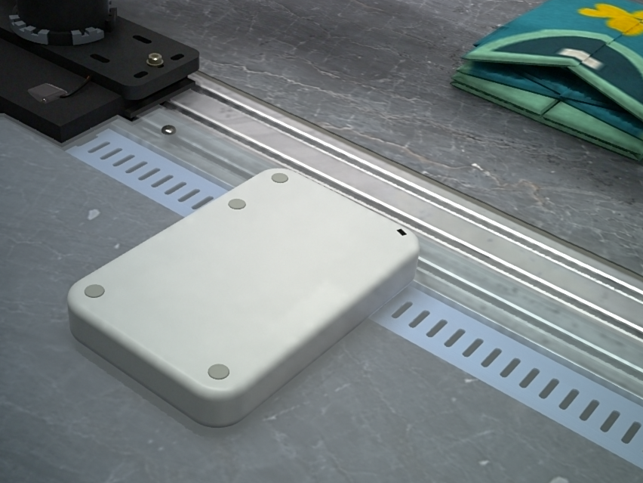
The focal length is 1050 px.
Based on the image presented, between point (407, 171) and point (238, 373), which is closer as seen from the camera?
point (238, 373)

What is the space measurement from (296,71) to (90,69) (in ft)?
0.49

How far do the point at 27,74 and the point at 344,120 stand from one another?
212 millimetres

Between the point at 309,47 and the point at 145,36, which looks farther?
the point at 309,47

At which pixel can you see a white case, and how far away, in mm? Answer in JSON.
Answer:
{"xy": [216, 267], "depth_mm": 525}

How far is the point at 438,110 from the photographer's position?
0.73 meters

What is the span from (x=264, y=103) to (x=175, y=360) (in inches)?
11.57

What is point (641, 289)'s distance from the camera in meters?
0.58

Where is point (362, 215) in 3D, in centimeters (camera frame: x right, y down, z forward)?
(2.2, -1.4, 57.1)

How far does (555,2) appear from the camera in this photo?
2.724 feet

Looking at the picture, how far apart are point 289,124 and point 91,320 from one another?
25.3cm

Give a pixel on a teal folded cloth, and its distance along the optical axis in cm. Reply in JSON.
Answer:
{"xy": [540, 58], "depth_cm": 72.7}

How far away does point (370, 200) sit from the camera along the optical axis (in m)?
0.64

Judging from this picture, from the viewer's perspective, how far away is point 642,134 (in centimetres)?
69.2

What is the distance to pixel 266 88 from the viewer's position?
2.411ft

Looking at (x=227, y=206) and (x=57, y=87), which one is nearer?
(x=227, y=206)

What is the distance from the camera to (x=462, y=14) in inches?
33.78

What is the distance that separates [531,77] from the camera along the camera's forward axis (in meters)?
0.74

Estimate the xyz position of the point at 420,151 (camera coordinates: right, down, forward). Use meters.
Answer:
(0.065, -0.058, 0.683)
